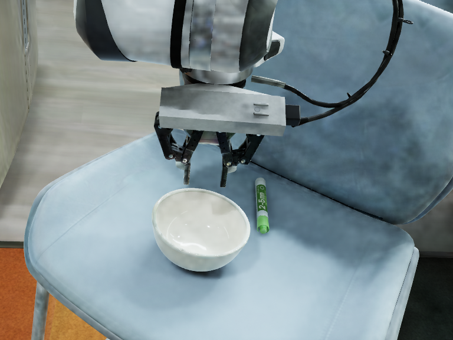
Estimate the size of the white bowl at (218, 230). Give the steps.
Physical span ≈ 12.8 cm
Edges: (153, 229), (250, 229)
Apparent span = 250 - 153 = 97 px
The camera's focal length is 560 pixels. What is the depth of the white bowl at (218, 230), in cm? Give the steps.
Distance from the camera = focal length * physical span / apparent span = 560 * 12.8 / 97 = 73.9 cm
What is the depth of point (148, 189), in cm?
85.2
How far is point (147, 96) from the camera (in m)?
2.238
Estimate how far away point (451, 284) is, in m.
1.662
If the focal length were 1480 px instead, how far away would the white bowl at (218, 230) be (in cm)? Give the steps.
Distance from the camera = focal length * physical span / apparent span = 1480 * 12.8 / 97 = 195.3 cm
